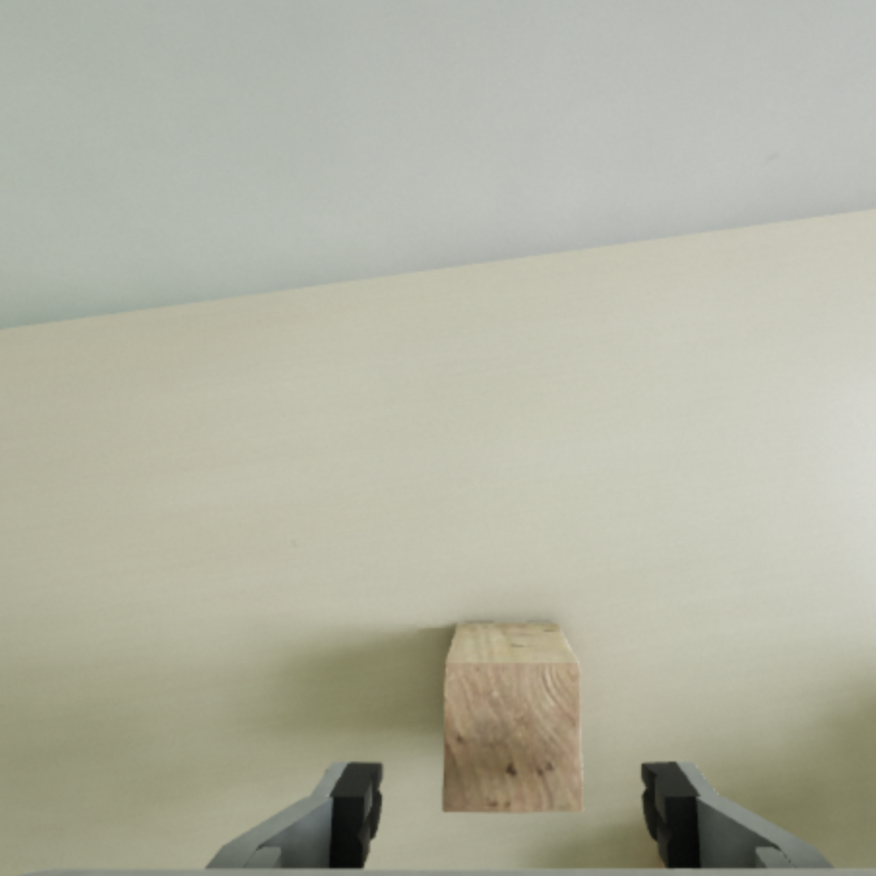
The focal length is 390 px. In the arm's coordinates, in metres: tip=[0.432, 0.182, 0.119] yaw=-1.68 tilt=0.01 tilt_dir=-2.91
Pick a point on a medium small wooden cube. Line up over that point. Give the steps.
Medium small wooden cube: pixel (485, 706)
Spot straight below the gripper: (509, 743)
Offset right in the image ≈ -0.008 m
Offset up in the image ≈ 0.012 m
Image right, in the arm's axes = (cos(yaw), sin(yaw)) = (cos(-1.68), sin(-1.68)) = (-0.109, -0.994)
Image up, in the arm's axes = (-sin(yaw), cos(yaw)) = (0.994, -0.109)
Move = offset right × image right + offset up × image up = -0.008 × (-0.109, -0.994) + 0.012 × (0.994, -0.109) = (0.013, 0.007) m
New position = tip + move = (0.432, 0.182) + (0.013, 0.007) = (0.445, 0.189) m
Distance to move = √(0.013² + 0.007²) = 0.015 m
Lined up already (within 0.02 m)? 0.015 < 0.02, so yes
